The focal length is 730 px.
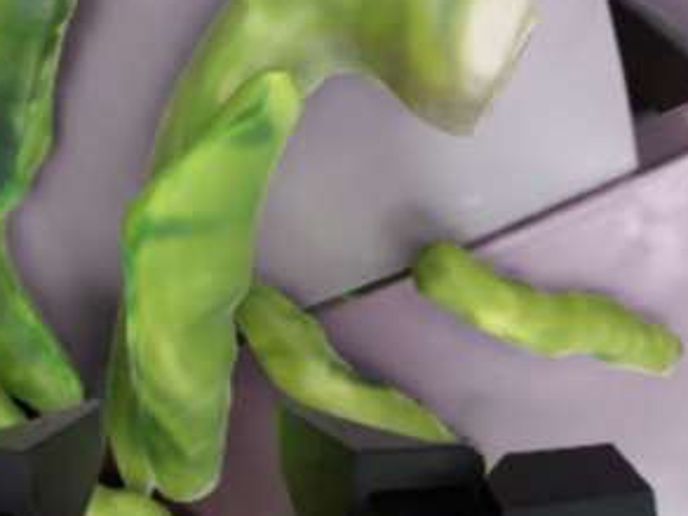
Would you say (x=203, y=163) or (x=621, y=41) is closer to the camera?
(x=203, y=163)

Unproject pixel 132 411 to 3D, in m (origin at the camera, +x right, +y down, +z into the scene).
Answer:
(-0.075, 0.056, 0.252)

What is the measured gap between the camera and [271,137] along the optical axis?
0.158 meters

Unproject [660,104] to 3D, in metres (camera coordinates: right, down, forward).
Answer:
(0.179, -0.083, 0.377)

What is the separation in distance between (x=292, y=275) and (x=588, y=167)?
4.57 inches

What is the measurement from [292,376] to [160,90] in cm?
11.2

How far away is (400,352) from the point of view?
0.297m

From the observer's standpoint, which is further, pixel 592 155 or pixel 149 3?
pixel 592 155

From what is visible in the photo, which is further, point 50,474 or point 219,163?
point 219,163

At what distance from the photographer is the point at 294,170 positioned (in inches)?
9.37

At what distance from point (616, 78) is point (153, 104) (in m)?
0.156

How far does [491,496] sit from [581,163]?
160 millimetres

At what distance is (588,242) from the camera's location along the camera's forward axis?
0.277 m

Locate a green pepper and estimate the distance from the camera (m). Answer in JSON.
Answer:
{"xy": [184, 209], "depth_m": 0.169}

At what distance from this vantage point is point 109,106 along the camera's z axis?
21.3 cm

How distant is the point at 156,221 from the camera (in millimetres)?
171

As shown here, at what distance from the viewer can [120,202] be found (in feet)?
0.769

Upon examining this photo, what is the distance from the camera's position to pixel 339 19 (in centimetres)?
17.9
